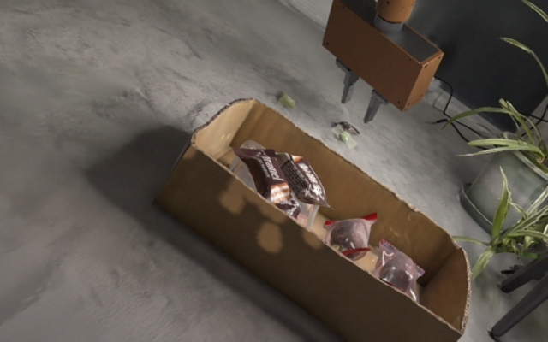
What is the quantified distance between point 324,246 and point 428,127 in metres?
0.807

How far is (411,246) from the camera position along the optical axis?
609mm

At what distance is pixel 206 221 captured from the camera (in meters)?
0.473

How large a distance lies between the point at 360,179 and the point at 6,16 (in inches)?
15.71

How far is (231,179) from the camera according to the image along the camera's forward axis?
0.453 m

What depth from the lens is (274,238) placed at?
1.505 ft

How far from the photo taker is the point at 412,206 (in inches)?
23.76

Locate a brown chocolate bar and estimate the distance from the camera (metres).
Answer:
[273, 191], 0.502 metres

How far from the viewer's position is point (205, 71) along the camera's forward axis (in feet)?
2.582

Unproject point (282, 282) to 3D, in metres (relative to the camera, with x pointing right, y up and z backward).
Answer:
(0.006, -0.089, -0.472)

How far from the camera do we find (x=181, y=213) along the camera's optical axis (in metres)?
0.478

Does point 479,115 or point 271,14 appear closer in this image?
point 271,14

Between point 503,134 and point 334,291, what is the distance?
0.540 m

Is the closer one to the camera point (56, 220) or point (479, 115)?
point (56, 220)

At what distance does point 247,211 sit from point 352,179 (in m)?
0.184

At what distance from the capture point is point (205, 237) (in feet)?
1.572

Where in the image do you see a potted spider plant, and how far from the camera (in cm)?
(499, 212), 67.5 cm

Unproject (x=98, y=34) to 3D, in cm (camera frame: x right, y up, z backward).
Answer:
(-20.5, 15.9, -69.5)

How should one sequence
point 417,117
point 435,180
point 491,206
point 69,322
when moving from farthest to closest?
1. point 417,117
2. point 435,180
3. point 491,206
4. point 69,322
